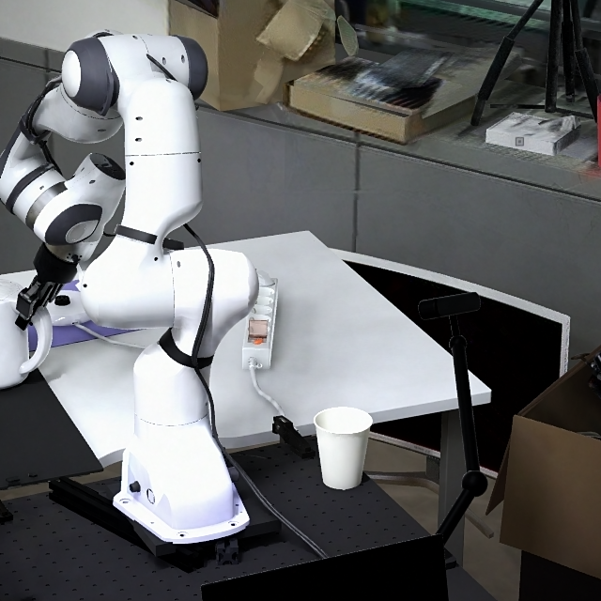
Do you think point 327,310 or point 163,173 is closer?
point 163,173

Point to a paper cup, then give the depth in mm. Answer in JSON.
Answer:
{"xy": [341, 434], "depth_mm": 3592}

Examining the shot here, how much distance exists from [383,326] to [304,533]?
850mm

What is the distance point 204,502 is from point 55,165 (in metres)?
0.67

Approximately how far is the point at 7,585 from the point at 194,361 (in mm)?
417

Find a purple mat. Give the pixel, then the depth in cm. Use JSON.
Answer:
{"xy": [64, 333], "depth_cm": 424.6}

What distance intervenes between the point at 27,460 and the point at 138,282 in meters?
0.55

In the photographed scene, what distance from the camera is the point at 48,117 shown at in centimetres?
361.8

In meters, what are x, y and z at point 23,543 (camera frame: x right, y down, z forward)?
(-0.410, 0.358, 3.491)

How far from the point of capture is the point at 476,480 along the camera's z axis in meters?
3.45

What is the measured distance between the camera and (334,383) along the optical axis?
407.3 cm

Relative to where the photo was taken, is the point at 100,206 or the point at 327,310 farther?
the point at 327,310

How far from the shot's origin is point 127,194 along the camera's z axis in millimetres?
3382

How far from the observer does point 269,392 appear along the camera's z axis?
403.6cm

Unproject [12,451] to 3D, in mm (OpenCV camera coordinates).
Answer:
(-463, 243, 3806)

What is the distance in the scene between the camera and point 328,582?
3.02m

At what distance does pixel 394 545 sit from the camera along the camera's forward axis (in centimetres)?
305.6

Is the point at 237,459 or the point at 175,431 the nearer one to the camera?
the point at 175,431

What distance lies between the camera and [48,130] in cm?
364.8

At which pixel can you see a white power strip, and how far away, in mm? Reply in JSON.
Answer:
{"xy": [262, 351], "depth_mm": 4105}
